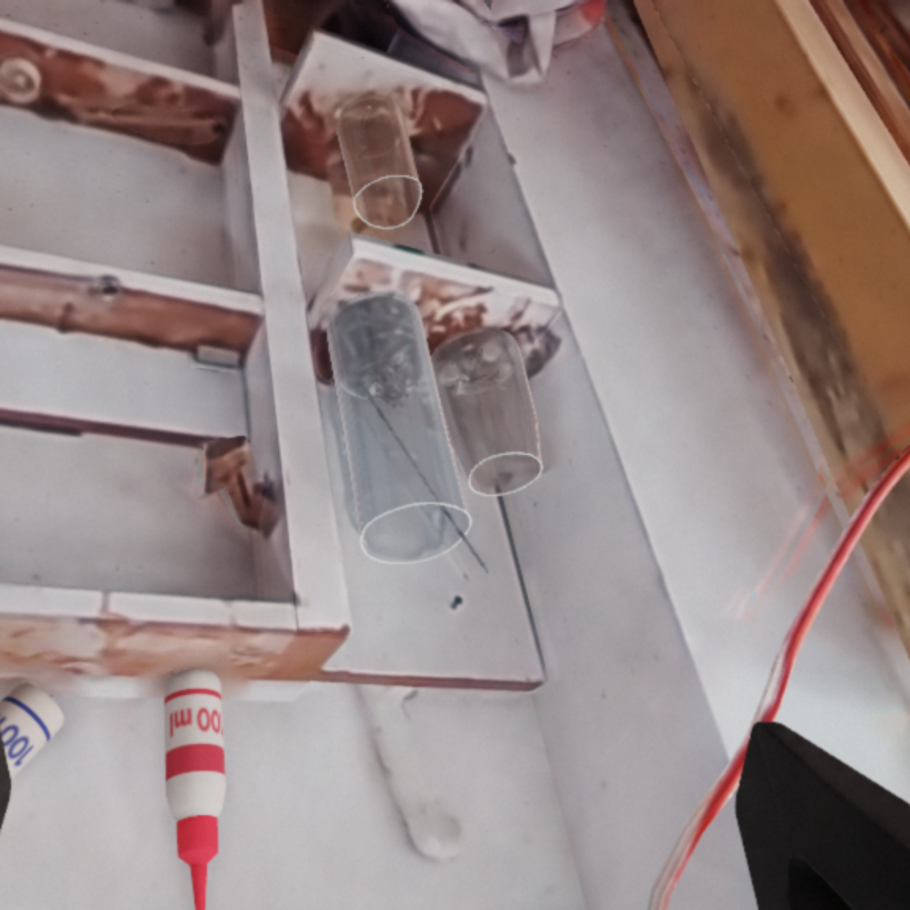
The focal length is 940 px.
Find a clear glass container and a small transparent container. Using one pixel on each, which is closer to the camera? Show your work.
Clear glass container: at (386, 378), depth ≈ 70.3 cm
Small transparent container: at (376, 204), depth ≈ 93.9 cm
Compare the depths: 70.3 < 93.9
Closer: clear glass container
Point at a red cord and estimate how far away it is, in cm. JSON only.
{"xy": [822, 588], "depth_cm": 53.8}
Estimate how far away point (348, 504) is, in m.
0.75
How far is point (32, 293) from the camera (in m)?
0.72
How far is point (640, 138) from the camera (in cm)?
105.1
